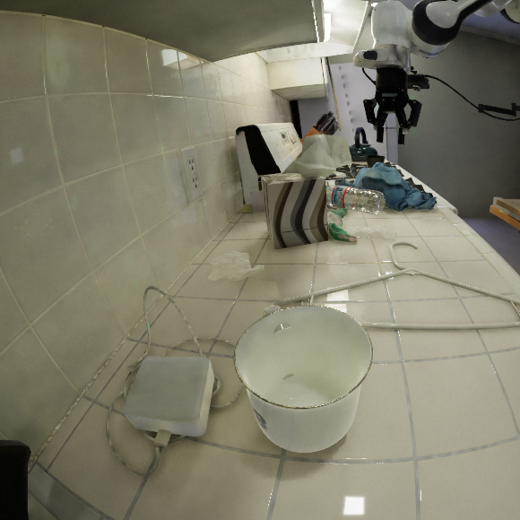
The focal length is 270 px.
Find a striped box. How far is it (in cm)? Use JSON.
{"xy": [283, 195], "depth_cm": 48.8}
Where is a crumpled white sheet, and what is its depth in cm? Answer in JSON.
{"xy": [322, 147], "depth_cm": 51.3}
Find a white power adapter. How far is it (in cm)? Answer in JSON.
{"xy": [186, 398], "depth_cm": 20.1}
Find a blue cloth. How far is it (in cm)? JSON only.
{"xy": [368, 177], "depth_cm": 67.2}
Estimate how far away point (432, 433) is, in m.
0.16
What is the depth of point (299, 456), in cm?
17.4
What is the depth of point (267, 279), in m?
0.44
